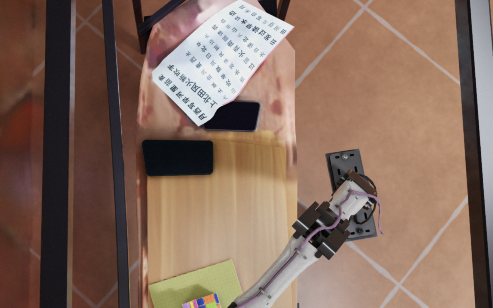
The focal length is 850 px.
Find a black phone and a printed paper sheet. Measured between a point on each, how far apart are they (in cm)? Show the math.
Black phone: pixel (165, 163), depth ≈ 195.6 cm
Printed paper sheet: pixel (214, 60), depth ≈ 204.8 cm
Difference in the image plane ≈ 27.0 cm
Depth difference = 204.8 - 195.6 = 9.2 cm
Distance = √(difference in the image plane² + depth difference²) = √(27.0² + 9.2²) = 28.5 cm
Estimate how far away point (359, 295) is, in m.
2.399
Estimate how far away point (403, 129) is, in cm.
252.9
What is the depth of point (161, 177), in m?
1.957
